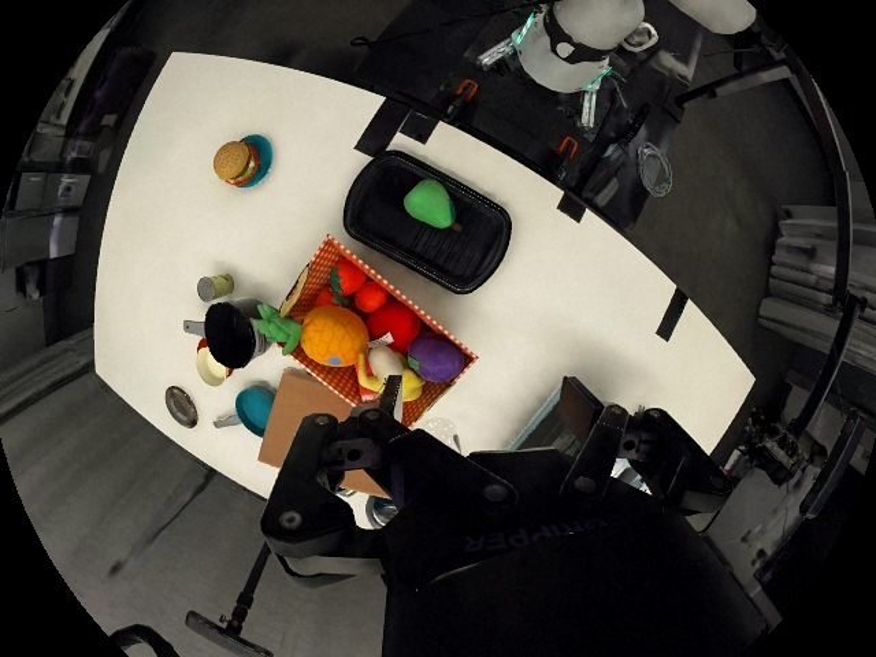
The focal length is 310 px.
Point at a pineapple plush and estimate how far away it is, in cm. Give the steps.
Location: (333, 334)
Edges: (315, 361), (328, 305)
Apparent span = √((328 − 315)² + (361 − 305)²) = 57 px
Actual span ≈ 7.9 cm
Distance = focal length × actual span / apparent span = 310 × 7.9 / 57 = 43.0 cm
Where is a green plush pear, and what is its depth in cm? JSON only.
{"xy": [434, 212], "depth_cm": 41.4}
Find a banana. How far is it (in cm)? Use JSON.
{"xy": [393, 364], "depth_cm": 42.0}
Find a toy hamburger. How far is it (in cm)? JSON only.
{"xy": [240, 167], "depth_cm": 38.0}
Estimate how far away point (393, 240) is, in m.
0.477
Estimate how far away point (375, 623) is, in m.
0.705
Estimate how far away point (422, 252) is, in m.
0.482
